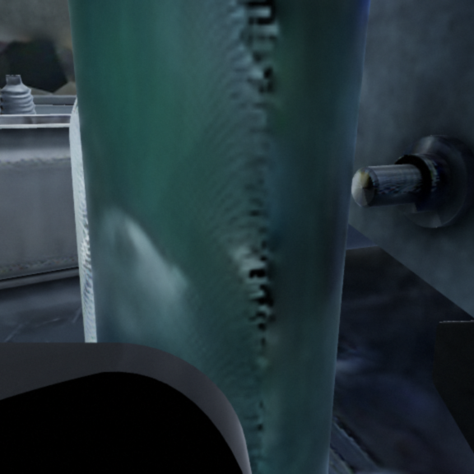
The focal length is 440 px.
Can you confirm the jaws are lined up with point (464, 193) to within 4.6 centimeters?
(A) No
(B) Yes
(A) No

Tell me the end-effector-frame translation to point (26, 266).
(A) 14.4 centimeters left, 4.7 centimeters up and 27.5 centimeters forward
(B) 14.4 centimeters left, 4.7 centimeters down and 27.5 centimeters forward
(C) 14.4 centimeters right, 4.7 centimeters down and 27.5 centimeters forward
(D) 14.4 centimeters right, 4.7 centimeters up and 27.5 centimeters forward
(B) 14.4 centimeters left, 4.7 centimeters down and 27.5 centimeters forward

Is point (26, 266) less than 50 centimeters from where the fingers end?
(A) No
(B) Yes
(B) Yes

